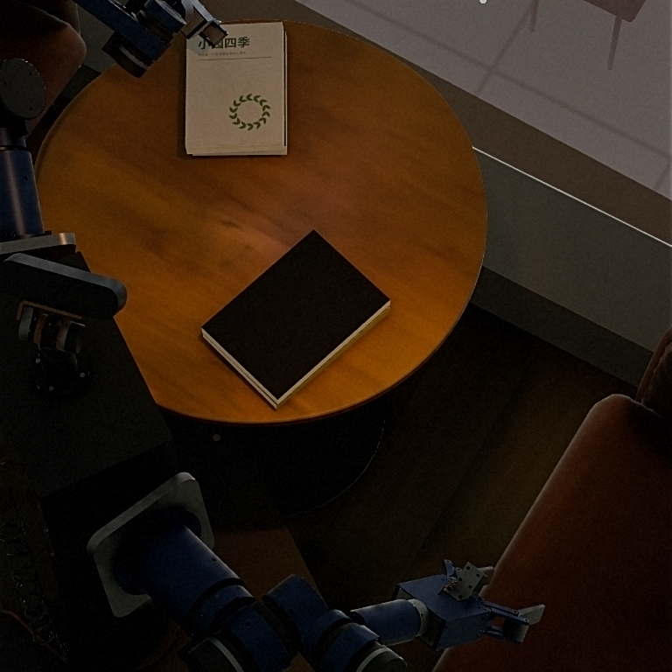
- Along the optical axis, what's the offset from the black book at (311,290) to pixel (12,4)?
(A) 0.45 m
(B) 0.32 m
(C) 0.22 m
(D) 0.64 m
- D
- Along the optical axis, what's the offset from the white book at (252,62) to pixel (495,351)?
(A) 0.68 m
(B) 0.44 m
- A
- Looking at this photo, what's the depth of pixel (660,513)?
(A) 4.21 m
(B) 1.14 m
(C) 2.19 m
(D) 8.10 m
- A
- camera to pixel (485,481) distance pls
(A) 2.15 m
(B) 4.68 m
- B
- Let me know the depth of pixel (451,509).
(A) 1.06 m
(B) 2.22 m
(C) 4.65 m
- C
- Between the black book at (311,290) and pixel (660,513), what's the distance?
(A) 0.69 m
(B) 3.45 m
(C) 2.02 m
(D) 1.19 m
- A
- Roughly how far is the white book at (252,62) from pixel (485,481) in the actual scene?
(A) 2.12 m
(B) 0.97 m
(C) 4.61 m
- B
